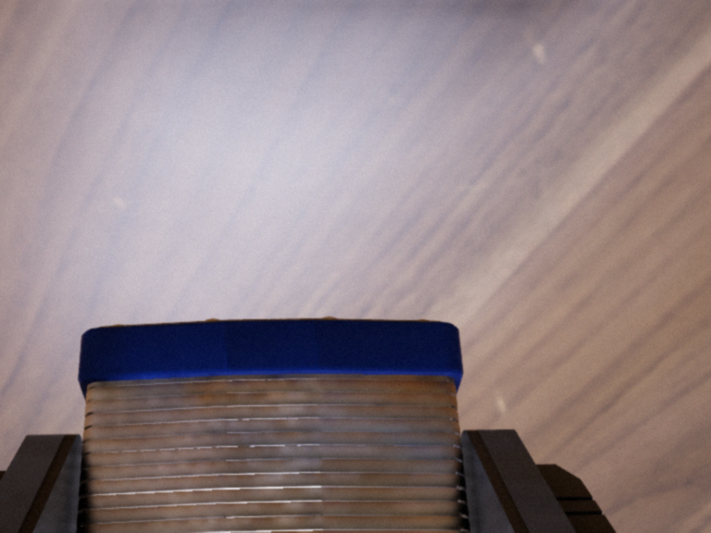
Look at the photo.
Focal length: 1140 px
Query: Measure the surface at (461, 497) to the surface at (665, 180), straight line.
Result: About 4.4 in
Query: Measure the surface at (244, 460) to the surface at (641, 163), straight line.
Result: About 4.8 in
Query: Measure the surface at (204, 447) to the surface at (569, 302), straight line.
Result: About 5.0 in
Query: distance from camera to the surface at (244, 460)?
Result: About 5.7 in
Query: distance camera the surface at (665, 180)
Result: About 9.2 in
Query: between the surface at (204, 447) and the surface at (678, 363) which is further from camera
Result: The surface at (678, 363)
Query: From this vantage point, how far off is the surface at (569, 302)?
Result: About 9.9 in
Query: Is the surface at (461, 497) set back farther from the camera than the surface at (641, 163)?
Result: No
